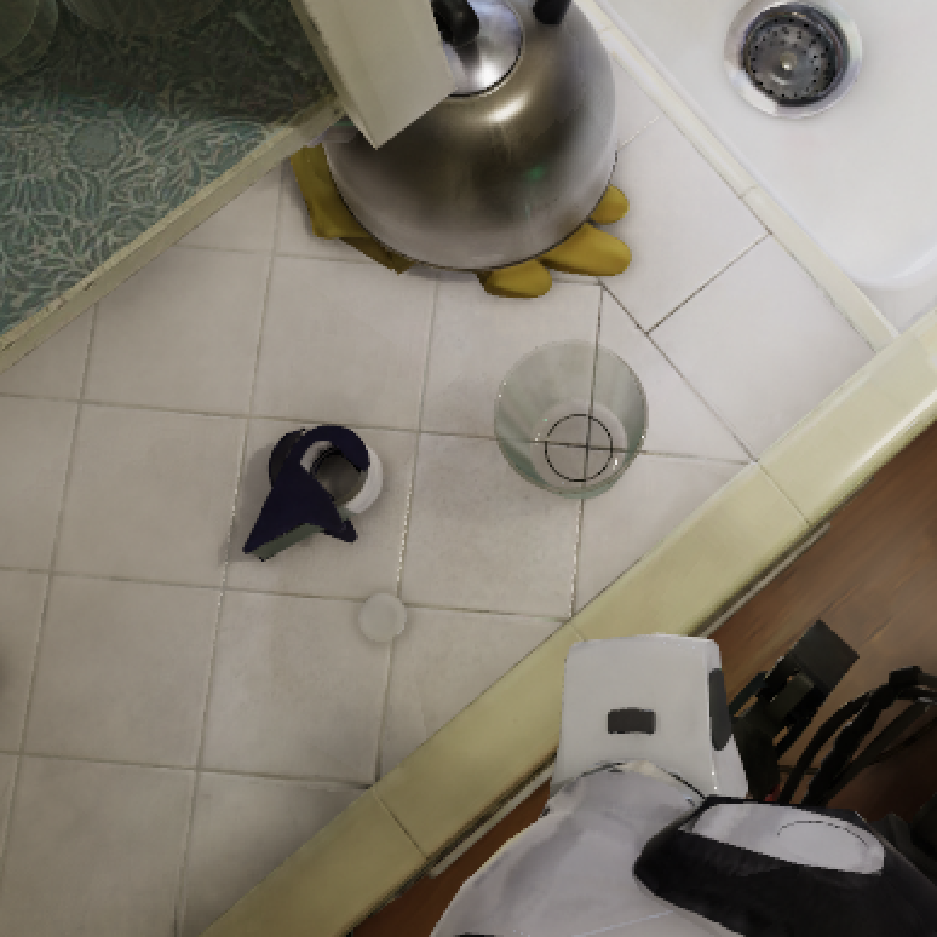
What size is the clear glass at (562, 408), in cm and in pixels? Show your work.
True size: about 8.7 cm
Edge pixels: (515, 362), (624, 470)
Size in pixels = sqrt((624 - 515)^2 + (470 - 362)^2) = 153 px
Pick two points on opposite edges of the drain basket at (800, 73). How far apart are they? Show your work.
True size: about 7.8 cm
Edge pixels: (743, 55), (837, 55)
Size in pixels = 837 - 743 = 94 px
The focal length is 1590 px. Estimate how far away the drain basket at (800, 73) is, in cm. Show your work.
Distance = focal length * true size / size in pixels = 1590 * 7.8 / 94 = 131.9 cm
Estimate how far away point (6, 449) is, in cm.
101.3
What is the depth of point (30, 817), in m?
0.959
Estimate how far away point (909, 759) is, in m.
1.855
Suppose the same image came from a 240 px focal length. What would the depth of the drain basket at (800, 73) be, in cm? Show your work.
Distance = focal length * true size / size in pixels = 240 * 7.8 / 94 = 19.9 cm
